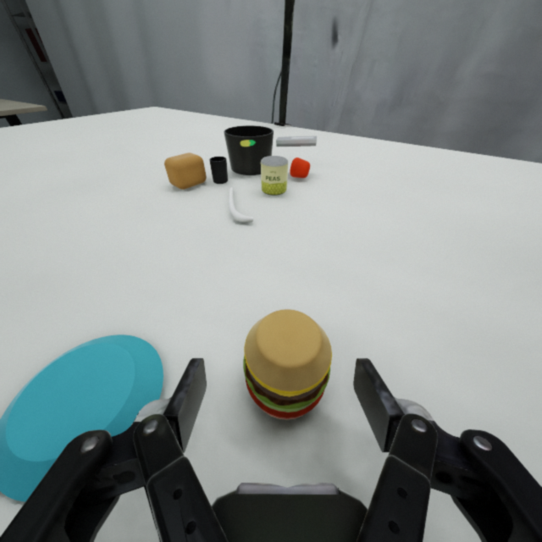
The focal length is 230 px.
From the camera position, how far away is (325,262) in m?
0.259

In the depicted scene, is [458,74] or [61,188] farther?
[458,74]

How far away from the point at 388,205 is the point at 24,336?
0.452 m

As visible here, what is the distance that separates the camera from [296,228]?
311 millimetres

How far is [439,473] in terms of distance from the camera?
0.266ft

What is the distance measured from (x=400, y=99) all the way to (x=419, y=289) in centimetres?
127.8

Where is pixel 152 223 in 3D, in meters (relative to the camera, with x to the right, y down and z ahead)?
(-0.166, -0.065, 0.319)

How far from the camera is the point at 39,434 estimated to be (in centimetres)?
12.8

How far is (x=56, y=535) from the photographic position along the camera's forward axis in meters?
0.061

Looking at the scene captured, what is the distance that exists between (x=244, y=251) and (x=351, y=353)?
159 mm

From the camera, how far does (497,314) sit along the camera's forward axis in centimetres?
20.6

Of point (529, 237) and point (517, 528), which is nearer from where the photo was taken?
point (517, 528)

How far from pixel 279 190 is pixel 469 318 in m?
0.296

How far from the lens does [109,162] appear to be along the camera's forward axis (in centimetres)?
51.2

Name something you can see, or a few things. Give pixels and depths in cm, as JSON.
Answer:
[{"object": "black beaker", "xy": [221, 173], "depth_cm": 40.7}, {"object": "toy burger", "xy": [298, 348], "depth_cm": 11.5}, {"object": "red tapered block", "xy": [302, 171], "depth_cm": 42.2}, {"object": "black pot", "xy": [246, 138], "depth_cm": 40.2}, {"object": "can", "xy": [275, 172], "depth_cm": 35.8}, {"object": "toy loaf", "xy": [186, 163], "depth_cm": 37.8}]

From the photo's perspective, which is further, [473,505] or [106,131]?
[106,131]

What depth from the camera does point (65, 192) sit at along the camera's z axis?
0.395 meters

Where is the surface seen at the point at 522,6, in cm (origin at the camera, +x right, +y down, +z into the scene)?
(86.0, -90.6, 78.6)
